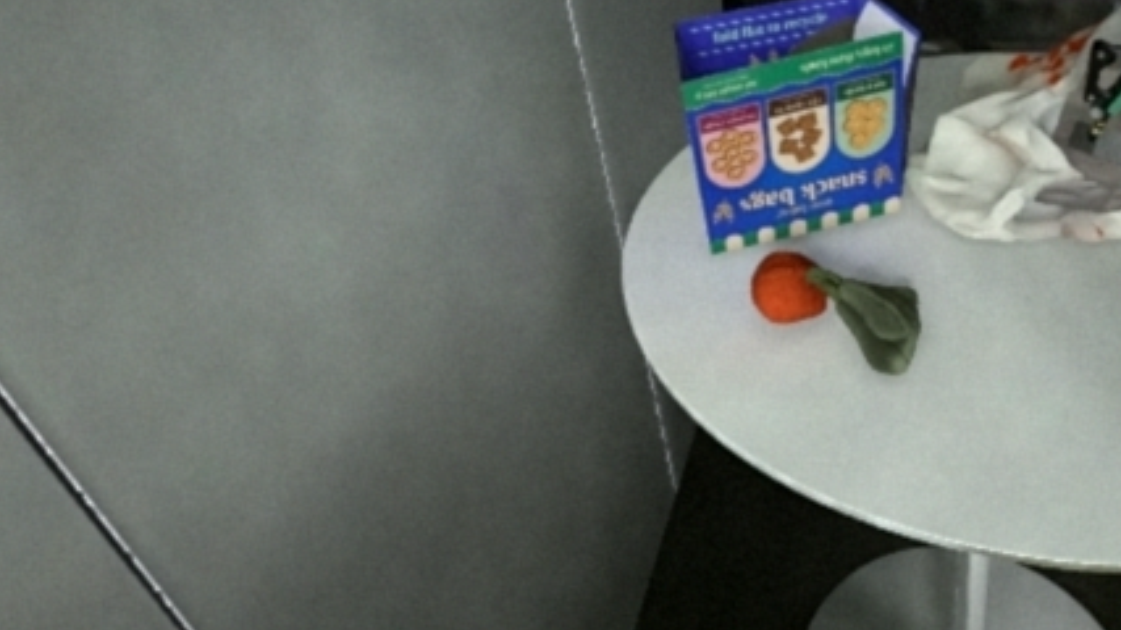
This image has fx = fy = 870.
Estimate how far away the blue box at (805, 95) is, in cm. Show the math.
Real span ~ 27.4 cm
Opposite edges: (787, 0), (831, 228)
Apparent span = sqrt((831 - 787)**2 + (228 - 0)**2) = 232 px
Depth = focal length * real span / apparent span = 870 * 27.4 / 232 = 102.8 cm
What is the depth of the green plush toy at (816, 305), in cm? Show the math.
Real span ~ 17.1 cm
Opposite edges: (750, 285), (918, 337)
Apparent span = sqrt((918 - 750)**2 + (337 - 285)**2) = 176 px
Depth = focal length * real span / apparent span = 870 * 17.1 / 176 = 84.5 cm
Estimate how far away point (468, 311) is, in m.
1.130
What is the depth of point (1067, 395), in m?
0.766
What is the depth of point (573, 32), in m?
1.437
